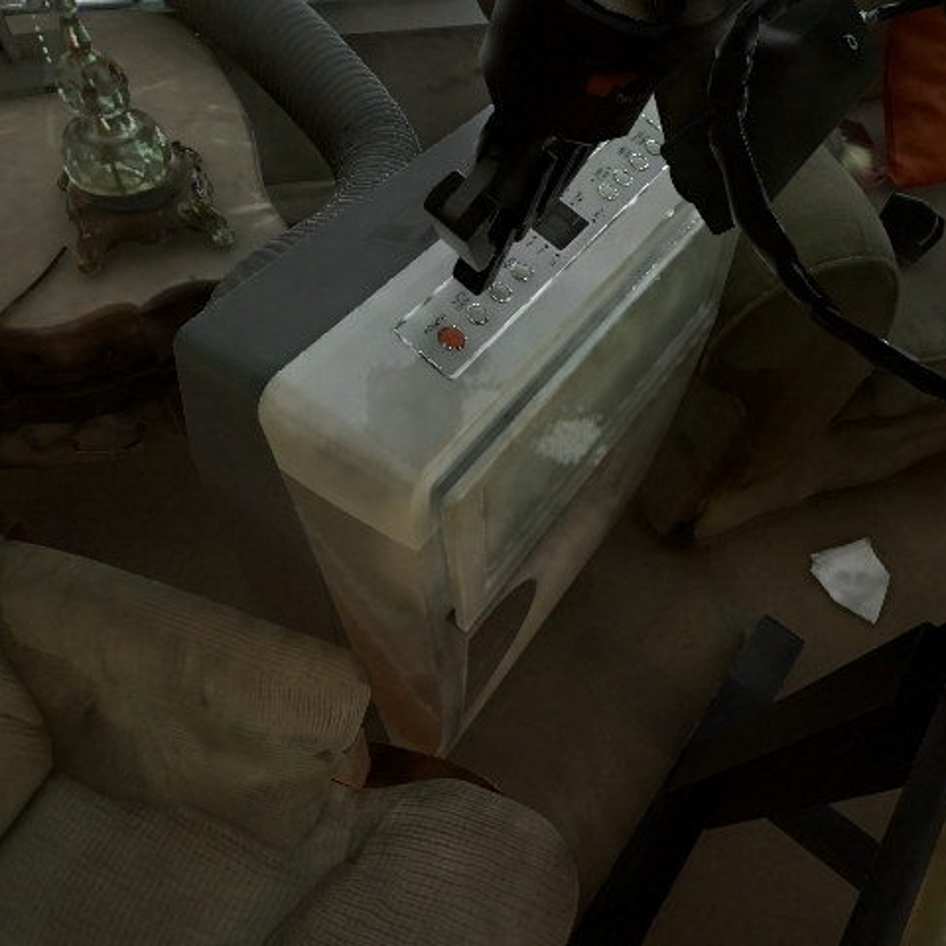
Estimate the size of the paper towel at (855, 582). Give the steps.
True span ≈ 14.2 cm
Edges: (836, 548), (876, 620)
Span in the image = √((876 − 836)² + (620 − 548)²) = 82 px
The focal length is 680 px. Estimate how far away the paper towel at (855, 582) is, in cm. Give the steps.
Distance = focal length × true span ÷ span in the image = 680 × 14.2 ÷ 82 = 117.8 cm
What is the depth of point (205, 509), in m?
1.243
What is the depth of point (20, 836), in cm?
61.3
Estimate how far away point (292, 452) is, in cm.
39.5
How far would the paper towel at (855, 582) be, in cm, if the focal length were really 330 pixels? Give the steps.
Distance = focal length × true span ÷ span in the image = 330 × 14.2 ÷ 82 = 57.1 cm
